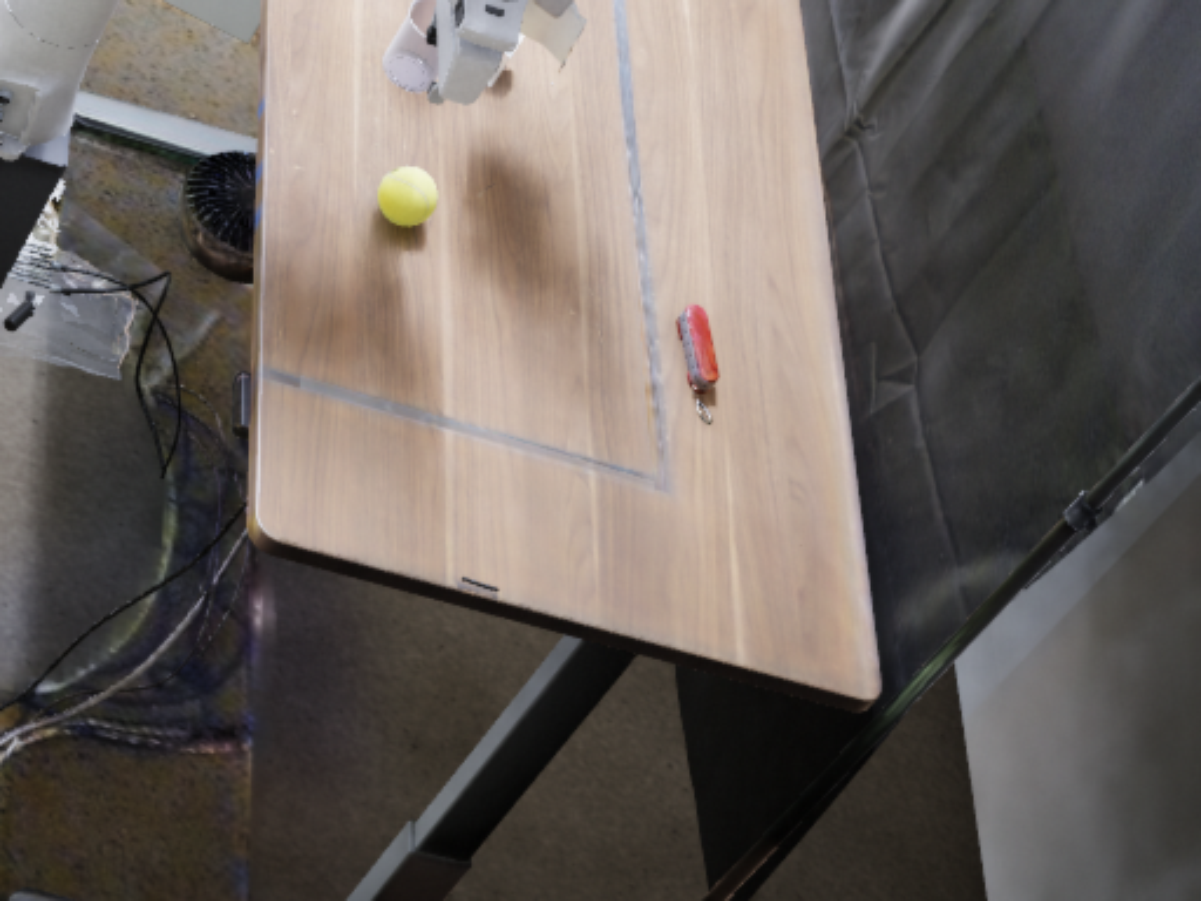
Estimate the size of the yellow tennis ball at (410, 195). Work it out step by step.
Physical size ~ 6.7 cm
Endpoints: (378, 195), (438, 195)
Size in pixels = 438 - 378 = 60 px
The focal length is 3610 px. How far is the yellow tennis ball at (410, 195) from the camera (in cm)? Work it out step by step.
Distance from the camera = focal length * physical size / size in pixels = 3610 * 6.7 / 60 = 403.1 cm
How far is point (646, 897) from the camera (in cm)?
478.8
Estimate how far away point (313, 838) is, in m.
4.589
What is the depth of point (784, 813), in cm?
412.5
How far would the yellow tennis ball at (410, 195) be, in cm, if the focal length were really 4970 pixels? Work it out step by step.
Distance from the camera = focal length * physical size / size in pixels = 4970 * 6.7 / 60 = 555.0 cm
